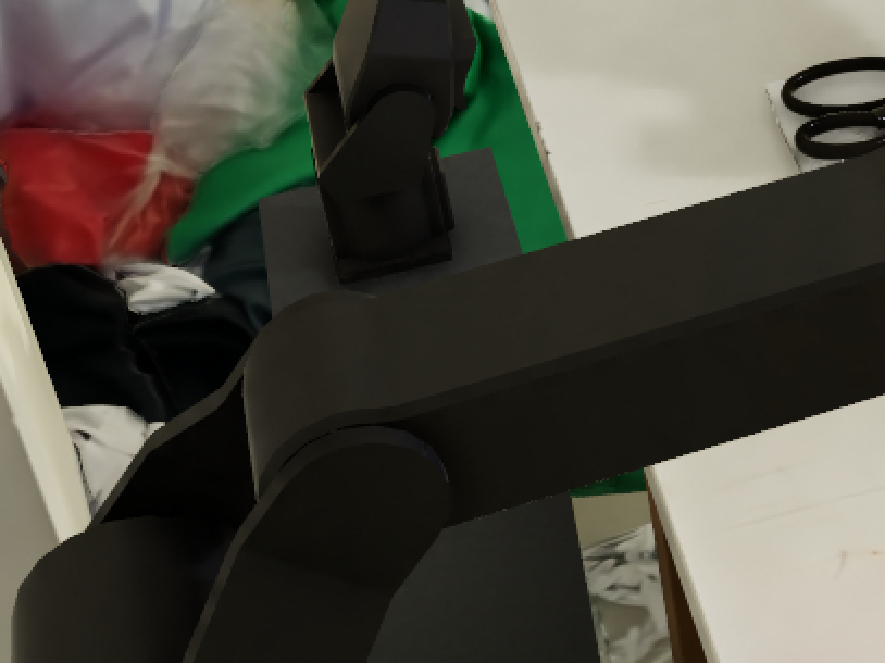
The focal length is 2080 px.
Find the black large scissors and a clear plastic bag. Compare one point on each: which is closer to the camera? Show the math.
Black large scissors: pixel (883, 116), depth ≈ 118.6 cm
Clear plastic bag: pixel (257, 77), depth ≈ 244.7 cm
Depths: 118.6 < 244.7
Closer: black large scissors
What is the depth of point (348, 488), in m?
0.403
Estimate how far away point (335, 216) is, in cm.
113.6
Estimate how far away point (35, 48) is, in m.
2.383
